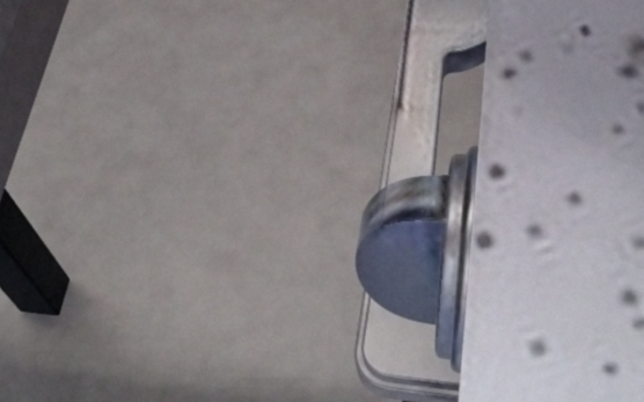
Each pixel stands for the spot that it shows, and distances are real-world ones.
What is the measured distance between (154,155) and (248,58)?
0.426 ft

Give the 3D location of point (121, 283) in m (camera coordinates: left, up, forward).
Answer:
(0.167, -0.068, 0.869)

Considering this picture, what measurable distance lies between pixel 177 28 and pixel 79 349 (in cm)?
32.7

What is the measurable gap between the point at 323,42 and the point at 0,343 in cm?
39.2

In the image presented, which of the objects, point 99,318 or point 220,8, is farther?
point 220,8

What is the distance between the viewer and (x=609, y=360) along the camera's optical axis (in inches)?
6.90

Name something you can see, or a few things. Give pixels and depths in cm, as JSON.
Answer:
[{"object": "knob", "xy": [388, 258], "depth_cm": 24.5}]

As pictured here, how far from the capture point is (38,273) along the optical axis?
0.810m

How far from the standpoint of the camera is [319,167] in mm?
907

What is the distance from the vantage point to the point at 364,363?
1.054 feet

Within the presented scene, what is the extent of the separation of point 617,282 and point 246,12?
84.8cm

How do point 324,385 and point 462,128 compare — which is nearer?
point 324,385

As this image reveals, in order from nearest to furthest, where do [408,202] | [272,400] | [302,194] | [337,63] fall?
[408,202]
[272,400]
[302,194]
[337,63]

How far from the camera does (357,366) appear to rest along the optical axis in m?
0.323

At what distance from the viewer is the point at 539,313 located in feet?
0.592

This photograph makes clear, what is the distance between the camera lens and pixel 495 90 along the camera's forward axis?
0.204m

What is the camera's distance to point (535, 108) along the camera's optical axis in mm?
201

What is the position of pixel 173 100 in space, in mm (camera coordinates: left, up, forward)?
(136, 92, 955)
